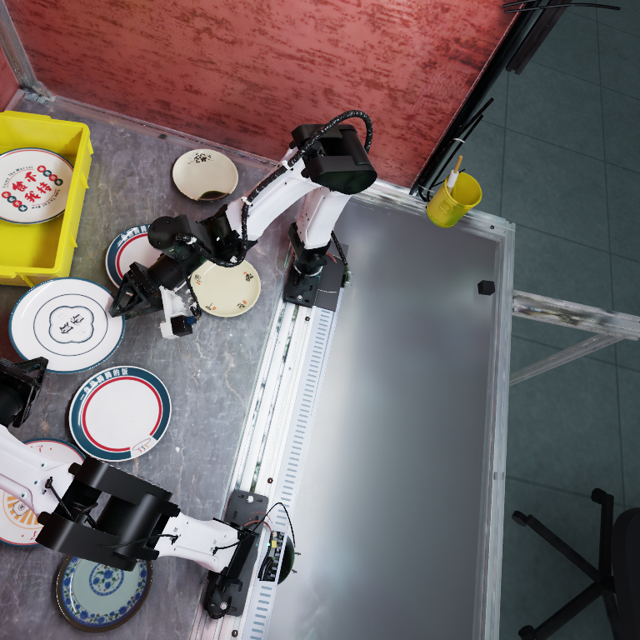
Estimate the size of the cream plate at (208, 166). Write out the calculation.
True size ≈ 15.2 cm
Edges: (172, 175), (238, 175)
Apparent size = 238 - 172 = 66 px
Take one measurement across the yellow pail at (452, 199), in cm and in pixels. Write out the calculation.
True size ≈ 9.0 cm
Edges: (440, 187), (466, 213)
Apparent size = √((466 - 440)² + (213 - 187)²) = 37 px
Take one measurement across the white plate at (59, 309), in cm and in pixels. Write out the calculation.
True size ≈ 18.1 cm
Edges: (66, 276), (66, 374)
Apparent size = 374 - 276 = 98 px
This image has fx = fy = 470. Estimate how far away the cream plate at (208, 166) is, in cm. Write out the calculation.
Depth = focal length × true size / apparent size = 470 × 15.2 / 66 = 108.2 cm
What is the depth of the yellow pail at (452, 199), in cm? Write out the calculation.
Depth = focal length × true size / apparent size = 470 × 9.0 / 37 = 114.3 cm
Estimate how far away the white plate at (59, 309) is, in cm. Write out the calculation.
Depth = focal length × true size / apparent size = 470 × 18.1 / 98 = 86.8 cm
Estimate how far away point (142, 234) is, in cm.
104.6
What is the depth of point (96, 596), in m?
0.80
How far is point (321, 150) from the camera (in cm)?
72.1
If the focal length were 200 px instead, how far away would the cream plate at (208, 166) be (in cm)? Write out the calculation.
Depth = focal length × true size / apparent size = 200 × 15.2 / 66 = 46.1 cm
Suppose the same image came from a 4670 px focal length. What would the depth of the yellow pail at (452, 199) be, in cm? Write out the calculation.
Depth = focal length × true size / apparent size = 4670 × 9.0 / 37 = 1135.9 cm
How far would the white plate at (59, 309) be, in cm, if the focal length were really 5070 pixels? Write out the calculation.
Depth = focal length × true size / apparent size = 5070 × 18.1 / 98 = 936.4 cm
